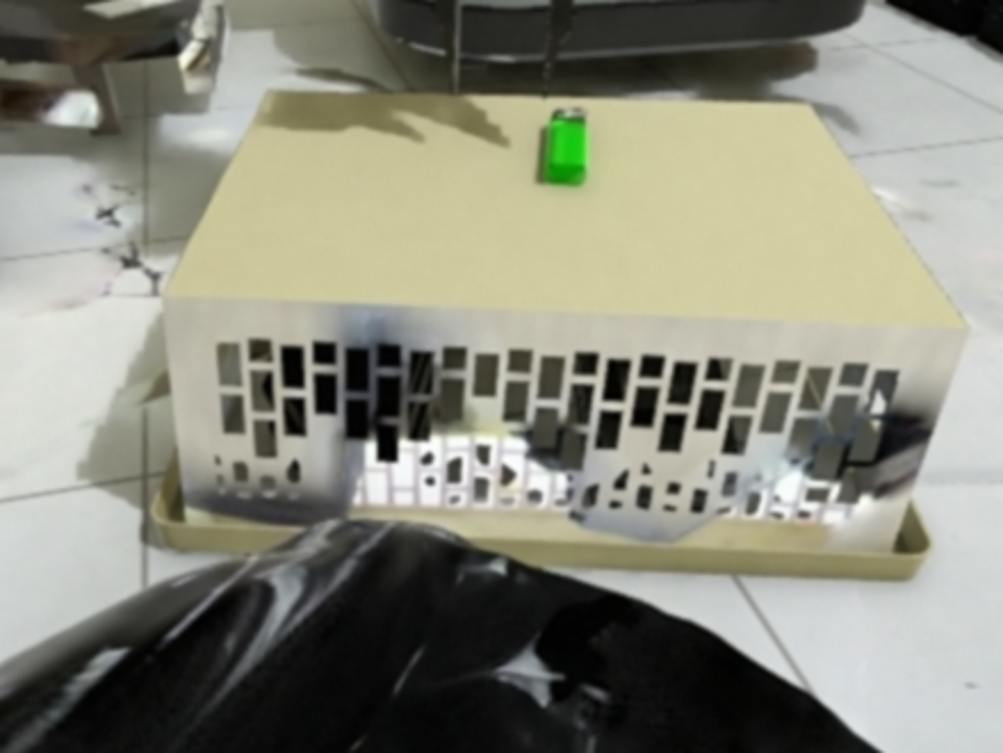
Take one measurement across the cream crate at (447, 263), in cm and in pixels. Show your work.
Real span ≈ 35.7 cm
Opposite edges: (162, 312), (963, 348)
Apparent span = √((963 − 162)² + (348 − 312)²) = 802 px
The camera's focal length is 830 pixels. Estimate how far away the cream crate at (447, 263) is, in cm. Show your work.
Depth = focal length × real span ÷ apparent span = 830 × 35.7 ÷ 802 = 36.9 cm
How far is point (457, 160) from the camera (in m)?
0.479
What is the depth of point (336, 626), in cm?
23.5
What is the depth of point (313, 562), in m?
0.237
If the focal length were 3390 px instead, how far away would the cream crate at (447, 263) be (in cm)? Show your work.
Depth = focal length × real span ÷ apparent span = 3390 × 35.7 ÷ 802 = 150.9 cm
